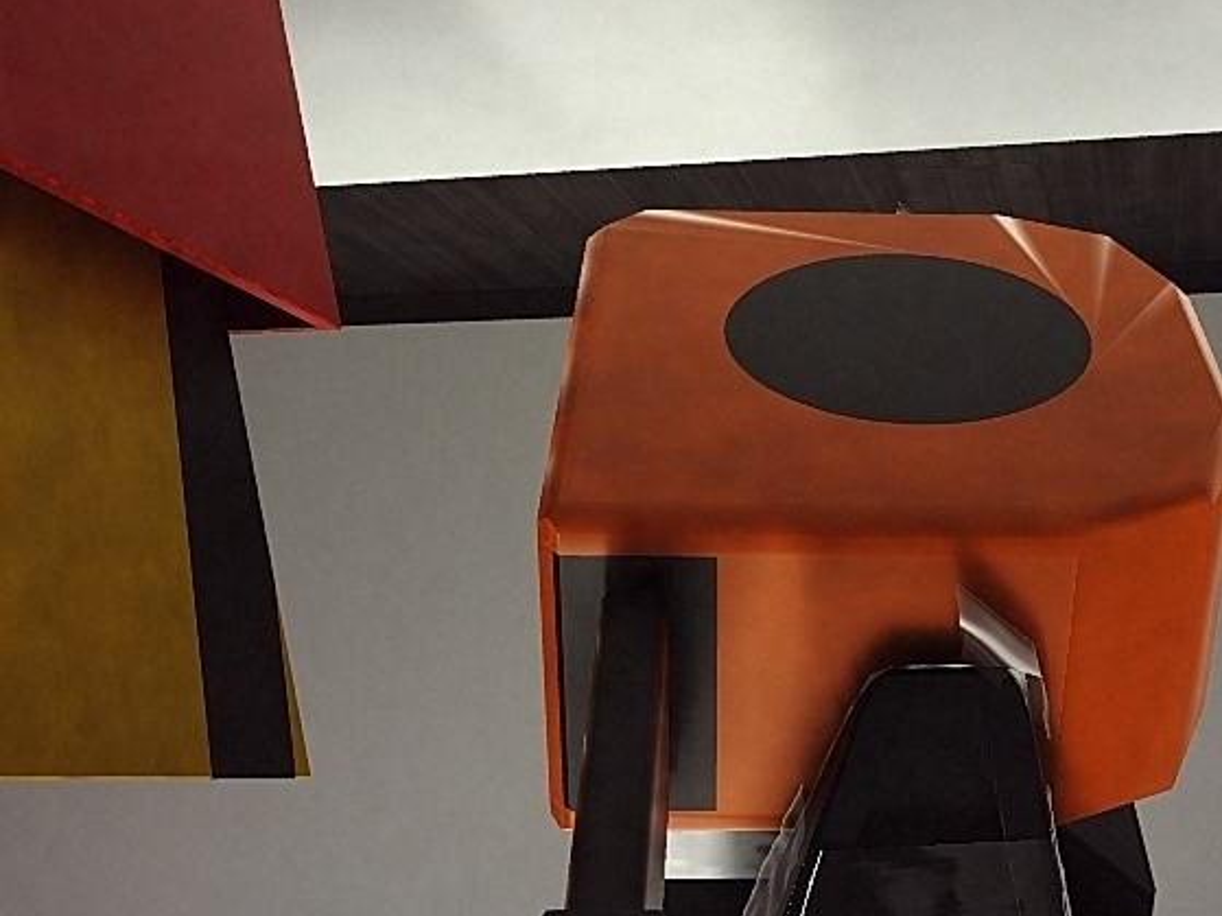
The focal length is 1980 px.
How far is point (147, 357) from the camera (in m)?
0.247
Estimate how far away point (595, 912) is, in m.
0.096
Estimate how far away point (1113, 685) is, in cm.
12.8
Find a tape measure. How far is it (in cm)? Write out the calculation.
Location: (840, 514)
Edges: (540, 606), (1219, 609)
Span in pixels = √((1219 − 540)² + (609 − 606)²) = 679 px
Actual span ≈ 4.4 cm
Distance = focal length × actual span ÷ span in pixels = 1980 × 4.4 ÷ 679 = 12.8 cm
